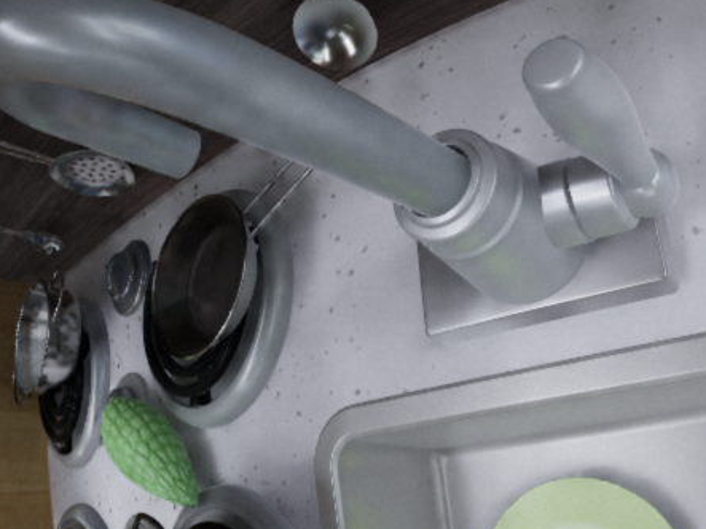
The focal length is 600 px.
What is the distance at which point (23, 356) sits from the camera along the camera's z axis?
434 millimetres

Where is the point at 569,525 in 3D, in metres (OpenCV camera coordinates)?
(0.093, 0.114, 0.233)

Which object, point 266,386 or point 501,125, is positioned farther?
point 266,386

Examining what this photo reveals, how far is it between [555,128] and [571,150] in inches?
3.87

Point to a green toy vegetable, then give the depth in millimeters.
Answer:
[133,435], 304 millimeters

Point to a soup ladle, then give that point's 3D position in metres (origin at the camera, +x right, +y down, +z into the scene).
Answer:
[330,26], at (-0.014, -0.100, 0.244)

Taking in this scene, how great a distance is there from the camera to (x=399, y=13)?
261mm

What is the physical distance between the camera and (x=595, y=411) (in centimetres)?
20.9

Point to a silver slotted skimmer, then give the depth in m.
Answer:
(67, 177), 0.336 m

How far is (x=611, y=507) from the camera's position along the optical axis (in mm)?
218

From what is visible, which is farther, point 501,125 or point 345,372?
point 345,372

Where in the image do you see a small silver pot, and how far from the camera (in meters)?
[54, 333], 0.387 meters

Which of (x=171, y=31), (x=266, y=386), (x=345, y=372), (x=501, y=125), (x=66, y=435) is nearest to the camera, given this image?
(x=171, y=31)

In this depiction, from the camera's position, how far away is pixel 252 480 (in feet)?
0.935

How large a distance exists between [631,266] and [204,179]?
27.2 cm

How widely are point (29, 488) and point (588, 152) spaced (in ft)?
1.669

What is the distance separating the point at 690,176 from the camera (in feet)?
0.591

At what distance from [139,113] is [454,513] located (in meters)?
0.228

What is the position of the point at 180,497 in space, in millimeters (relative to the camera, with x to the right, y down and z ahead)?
(-94, 113, 288)

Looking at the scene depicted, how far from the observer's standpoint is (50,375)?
0.389 m

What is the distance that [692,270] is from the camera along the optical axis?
17.3 cm

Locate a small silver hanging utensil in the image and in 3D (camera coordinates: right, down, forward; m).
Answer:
[35, 235], at (-0.232, -0.032, 0.404)
